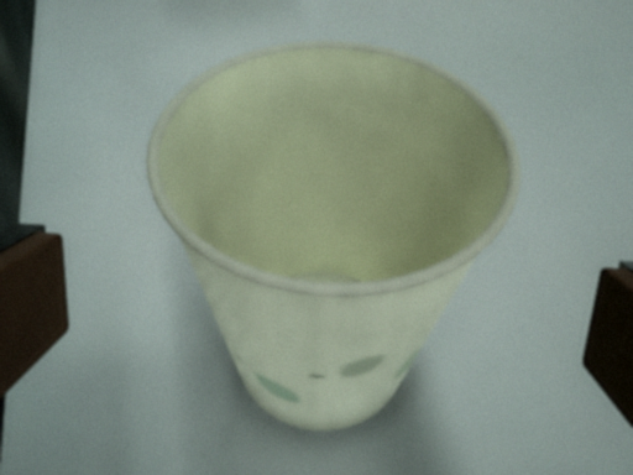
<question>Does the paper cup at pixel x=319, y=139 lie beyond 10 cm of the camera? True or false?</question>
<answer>true</answer>
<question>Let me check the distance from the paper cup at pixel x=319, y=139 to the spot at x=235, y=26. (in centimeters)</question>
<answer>16.8</answer>
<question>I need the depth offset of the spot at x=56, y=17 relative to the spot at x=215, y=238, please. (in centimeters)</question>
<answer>14.8</answer>
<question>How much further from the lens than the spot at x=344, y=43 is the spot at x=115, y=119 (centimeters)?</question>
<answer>11.0</answer>
